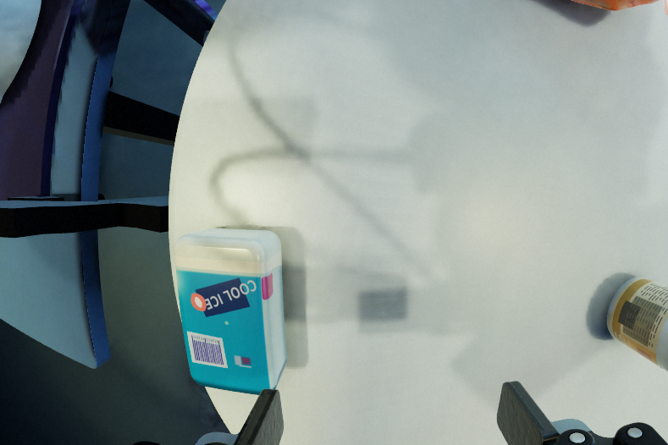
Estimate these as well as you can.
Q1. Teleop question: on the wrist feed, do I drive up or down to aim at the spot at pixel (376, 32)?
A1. Up.

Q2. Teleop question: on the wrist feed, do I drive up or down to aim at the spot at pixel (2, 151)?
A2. Up.

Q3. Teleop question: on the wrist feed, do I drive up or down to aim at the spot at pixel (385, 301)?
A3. Up.

